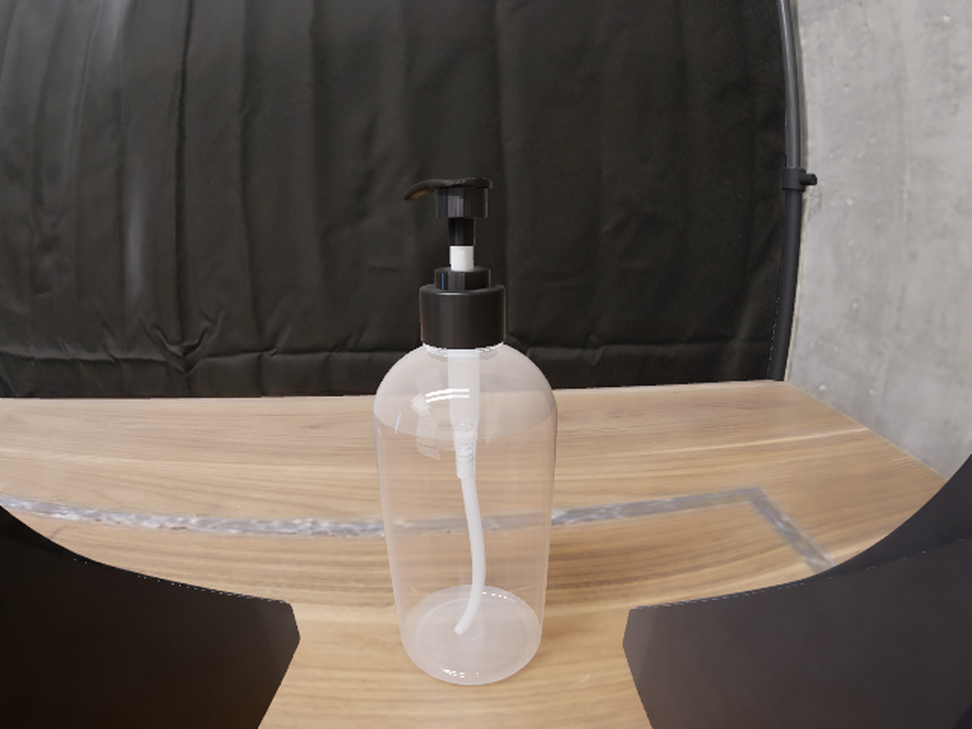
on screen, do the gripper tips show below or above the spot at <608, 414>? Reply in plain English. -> In the photo, the gripper tips are below the spot at <608, 414>.
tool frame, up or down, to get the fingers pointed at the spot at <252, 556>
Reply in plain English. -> In the end effector's frame, the vertical direction toward the spot at <252, 556> is down.
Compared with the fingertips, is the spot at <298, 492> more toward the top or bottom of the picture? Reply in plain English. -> The spot at <298, 492> is nearer the top of the picture than the fingertips.
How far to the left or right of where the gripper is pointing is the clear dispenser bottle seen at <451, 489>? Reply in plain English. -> For the clear dispenser bottle seen at <451, 489>: 0.005 metres to the left.
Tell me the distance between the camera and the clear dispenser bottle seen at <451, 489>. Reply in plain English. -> It's 0.156 metres away.
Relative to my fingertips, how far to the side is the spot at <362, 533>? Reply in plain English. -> Maybe 0.076 metres to the left.
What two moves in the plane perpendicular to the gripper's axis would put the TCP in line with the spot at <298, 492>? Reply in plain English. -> Aligning the claw with the spot at <298, 492> in gripper coordinates takes 0.138 metres to the left and 0.097 metres down.
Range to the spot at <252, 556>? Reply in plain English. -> Roughly 0.272 metres.
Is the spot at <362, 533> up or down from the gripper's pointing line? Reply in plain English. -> In the gripper's frame, pointing straight at the spot at <362, 533> requires the gripper to move down.
